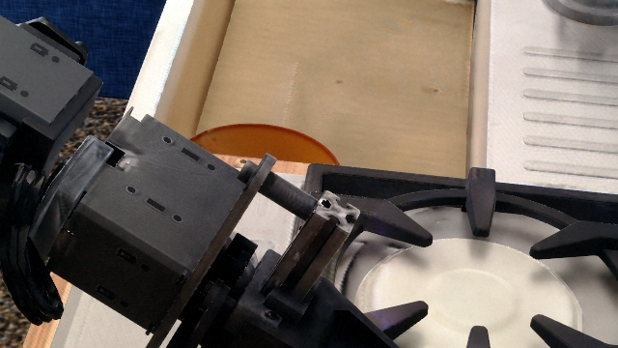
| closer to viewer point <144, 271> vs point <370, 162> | point <144, 271> |
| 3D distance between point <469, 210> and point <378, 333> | 16.3 cm |
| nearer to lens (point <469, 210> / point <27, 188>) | point <27, 188> |
